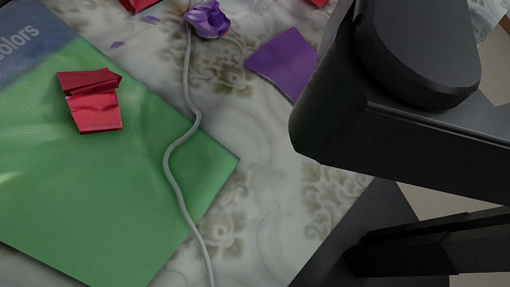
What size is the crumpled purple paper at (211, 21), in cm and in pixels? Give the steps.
Actual size: about 5.6 cm
Endpoints: (196, 4), (223, 35)
Size in the image = sqrt((223 - 196)^2 + (35 - 4)^2) = 41 px
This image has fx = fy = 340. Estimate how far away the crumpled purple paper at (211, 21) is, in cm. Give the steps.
Depth = focal length * actual size / size in the image = 340 * 5.6 / 41 = 46.4 cm
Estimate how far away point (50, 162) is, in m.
0.33
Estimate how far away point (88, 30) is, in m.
0.41
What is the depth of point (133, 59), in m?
0.43
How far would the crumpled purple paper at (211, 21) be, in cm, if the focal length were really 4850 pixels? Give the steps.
Depth = focal length * actual size / size in the image = 4850 * 5.6 / 41 = 662.4 cm
